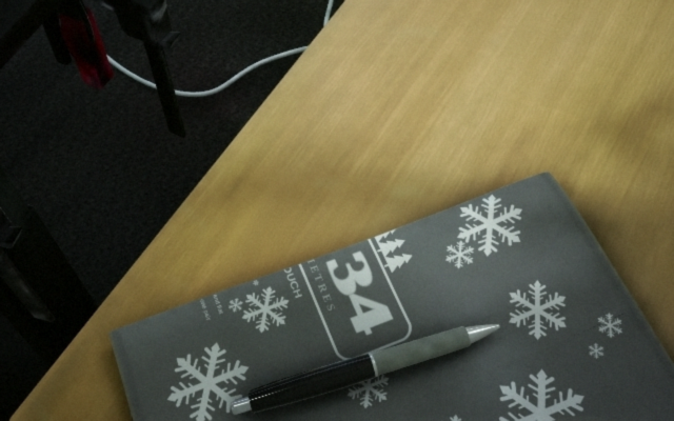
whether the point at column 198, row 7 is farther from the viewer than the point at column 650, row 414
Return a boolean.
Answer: True
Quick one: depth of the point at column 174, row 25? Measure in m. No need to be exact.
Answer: 1.7 metres
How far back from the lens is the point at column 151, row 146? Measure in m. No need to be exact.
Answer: 1.5 metres
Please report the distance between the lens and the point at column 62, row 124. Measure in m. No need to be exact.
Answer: 1.5 metres
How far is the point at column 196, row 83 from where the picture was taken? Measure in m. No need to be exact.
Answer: 1.6 metres
